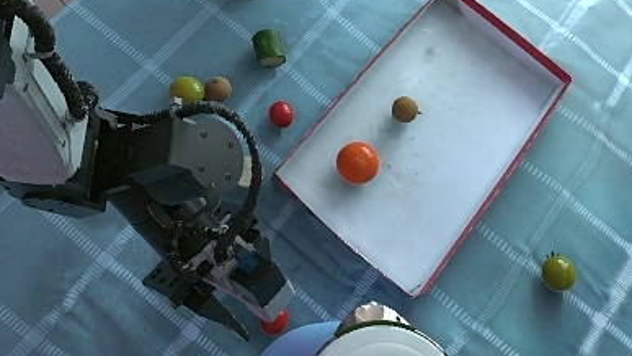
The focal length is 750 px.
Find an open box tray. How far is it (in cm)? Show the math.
Position in the image: (472, 51)
Endpoints: (357, 75), (496, 192)
Apparent size = √((496 - 357)² + (192 - 75)²) = 182 px
Real size ≈ 19.3 cm
Depth = focal length × real size / apparent size = 750 × 19.3 / 182 = 79.5 cm
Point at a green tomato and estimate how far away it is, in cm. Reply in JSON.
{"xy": [564, 276], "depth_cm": 75.2}
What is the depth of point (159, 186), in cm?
56.7
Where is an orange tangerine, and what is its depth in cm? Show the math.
Position in the image: (353, 162)
Endpoints: (336, 163), (378, 163)
Apparent size = 378 - 336 = 42 px
Real size ≈ 4.2 cm
Depth = focal length × real size / apparent size = 750 × 4.2 / 42 = 75.0 cm
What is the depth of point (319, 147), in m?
0.779
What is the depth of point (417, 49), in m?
0.847
